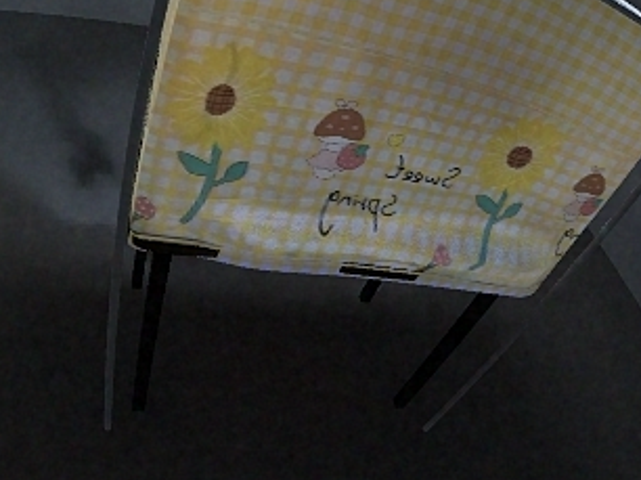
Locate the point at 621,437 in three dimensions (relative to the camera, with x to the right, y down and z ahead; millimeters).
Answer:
(1317, 848, 2056)

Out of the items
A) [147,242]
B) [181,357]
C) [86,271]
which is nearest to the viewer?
[147,242]

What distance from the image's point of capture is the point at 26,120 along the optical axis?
2240 millimetres

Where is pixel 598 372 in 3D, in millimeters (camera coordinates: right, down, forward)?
(1311, 610, 2322)

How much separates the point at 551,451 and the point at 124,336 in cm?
160.9

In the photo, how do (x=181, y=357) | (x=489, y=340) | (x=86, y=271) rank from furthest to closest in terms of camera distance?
(x=489, y=340) > (x=86, y=271) > (x=181, y=357)

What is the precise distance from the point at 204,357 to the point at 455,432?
0.903 meters

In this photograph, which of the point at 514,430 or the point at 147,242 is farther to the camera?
the point at 514,430

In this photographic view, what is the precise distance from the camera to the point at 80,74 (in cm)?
264.8

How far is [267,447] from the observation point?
1.542 meters

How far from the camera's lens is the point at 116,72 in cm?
276.8

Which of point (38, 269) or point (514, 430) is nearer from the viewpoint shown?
point (38, 269)

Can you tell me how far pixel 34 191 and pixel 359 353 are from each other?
139.0cm

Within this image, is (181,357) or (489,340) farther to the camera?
(489,340)

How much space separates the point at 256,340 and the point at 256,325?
0.063 metres

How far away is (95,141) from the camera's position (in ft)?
7.520

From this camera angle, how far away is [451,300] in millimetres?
2323

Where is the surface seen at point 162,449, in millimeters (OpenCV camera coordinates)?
(-449, 579, 1424)

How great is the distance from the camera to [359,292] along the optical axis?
2.164 meters

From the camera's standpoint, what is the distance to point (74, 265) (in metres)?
1.779

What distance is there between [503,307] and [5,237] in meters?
2.101

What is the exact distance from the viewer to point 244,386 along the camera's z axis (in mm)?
1672

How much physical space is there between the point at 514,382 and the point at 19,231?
1991mm
